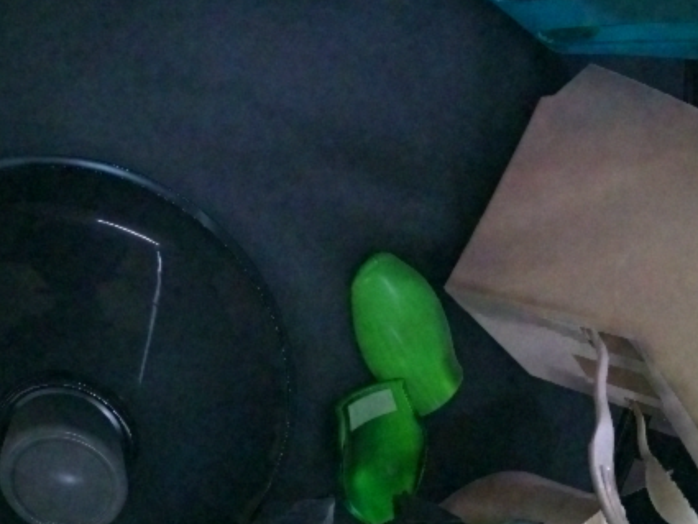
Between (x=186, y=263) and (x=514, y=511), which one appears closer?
(x=186, y=263)

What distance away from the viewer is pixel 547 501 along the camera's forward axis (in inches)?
5.40

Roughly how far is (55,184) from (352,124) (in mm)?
79

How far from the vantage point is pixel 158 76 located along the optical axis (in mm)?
93

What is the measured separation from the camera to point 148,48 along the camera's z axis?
0.090 meters

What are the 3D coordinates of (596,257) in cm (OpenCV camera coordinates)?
(6.3, -0.1, 10.3)

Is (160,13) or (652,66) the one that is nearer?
(160,13)

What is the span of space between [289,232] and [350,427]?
0.059m

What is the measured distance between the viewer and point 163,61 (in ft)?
0.304

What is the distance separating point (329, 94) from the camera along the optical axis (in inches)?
4.60

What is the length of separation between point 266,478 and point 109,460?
5.2 centimetres

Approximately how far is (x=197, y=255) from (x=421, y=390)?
8.2cm

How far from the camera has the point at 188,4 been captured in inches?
3.66

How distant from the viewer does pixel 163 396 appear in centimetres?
8.9

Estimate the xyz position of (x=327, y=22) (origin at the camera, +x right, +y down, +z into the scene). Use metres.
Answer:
(-0.006, -0.067, 0.113)

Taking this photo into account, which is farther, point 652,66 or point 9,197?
point 652,66

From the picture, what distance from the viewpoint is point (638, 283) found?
0.091 metres
